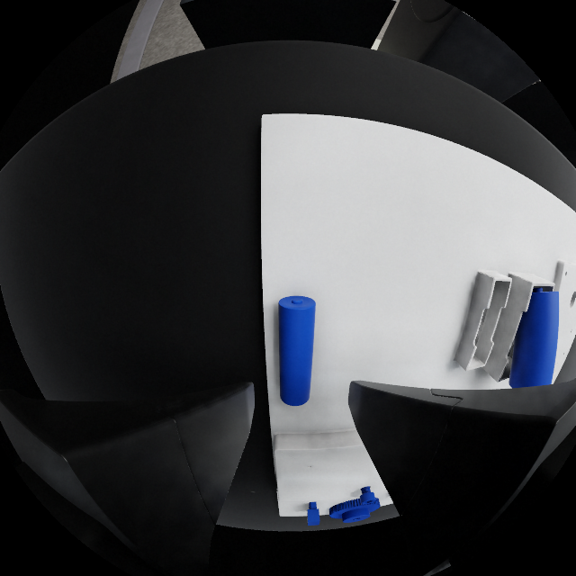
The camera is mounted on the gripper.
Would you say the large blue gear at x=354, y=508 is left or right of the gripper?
right

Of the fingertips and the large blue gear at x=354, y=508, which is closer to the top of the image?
the fingertips

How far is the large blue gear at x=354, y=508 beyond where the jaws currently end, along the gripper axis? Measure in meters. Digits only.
0.065

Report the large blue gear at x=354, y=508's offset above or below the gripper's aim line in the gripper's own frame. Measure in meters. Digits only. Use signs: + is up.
-0.212

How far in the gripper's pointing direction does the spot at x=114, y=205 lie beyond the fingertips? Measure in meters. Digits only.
0.012

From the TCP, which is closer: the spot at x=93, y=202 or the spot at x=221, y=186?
spot at x=221, y=186

